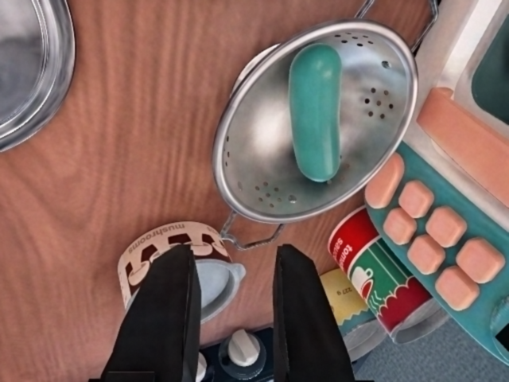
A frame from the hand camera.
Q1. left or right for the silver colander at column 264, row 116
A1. right

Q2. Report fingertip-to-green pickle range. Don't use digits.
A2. eighty millimetres

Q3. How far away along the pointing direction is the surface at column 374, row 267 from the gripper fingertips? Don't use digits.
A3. eighty-four millimetres

